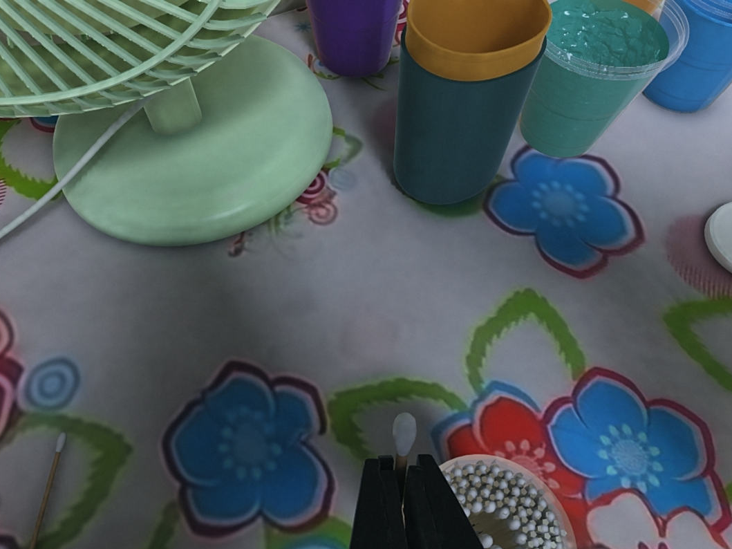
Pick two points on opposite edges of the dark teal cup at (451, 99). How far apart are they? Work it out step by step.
True span ≈ 6.3 cm
Edges: (397, 96), (523, 104)
Span in the image = √((523 - 397)² + (104 - 96)²) = 126 px
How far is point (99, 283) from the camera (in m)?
0.299
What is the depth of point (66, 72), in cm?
21.3
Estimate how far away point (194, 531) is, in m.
0.234
